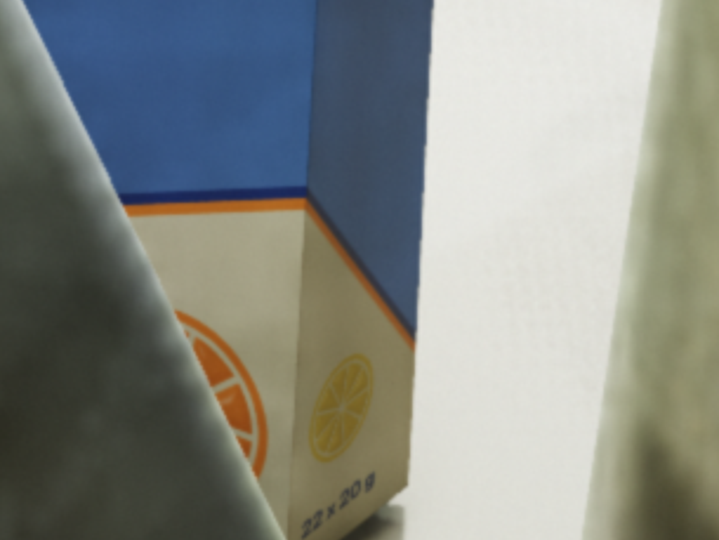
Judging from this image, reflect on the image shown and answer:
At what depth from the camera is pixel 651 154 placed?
2.345 ft

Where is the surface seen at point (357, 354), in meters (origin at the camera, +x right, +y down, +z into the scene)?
(-0.001, 0.020, 0.996)

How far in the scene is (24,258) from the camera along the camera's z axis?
508 millimetres

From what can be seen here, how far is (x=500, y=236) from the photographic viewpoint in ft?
3.936

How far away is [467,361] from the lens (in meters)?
1.122

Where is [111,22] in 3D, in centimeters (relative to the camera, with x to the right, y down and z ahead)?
(-5.6, -5.6, 96.4)

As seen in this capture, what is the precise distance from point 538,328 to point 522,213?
78 mm

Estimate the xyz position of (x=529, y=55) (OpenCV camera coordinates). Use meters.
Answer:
(0.053, -0.067, 1.332)

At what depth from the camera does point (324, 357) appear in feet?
3.219

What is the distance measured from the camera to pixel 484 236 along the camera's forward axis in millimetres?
1199

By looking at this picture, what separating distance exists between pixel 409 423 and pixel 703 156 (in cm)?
34.6

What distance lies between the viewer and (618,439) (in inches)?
28.75

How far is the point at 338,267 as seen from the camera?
974 mm

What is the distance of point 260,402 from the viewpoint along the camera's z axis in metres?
0.980

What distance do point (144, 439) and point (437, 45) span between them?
0.865m
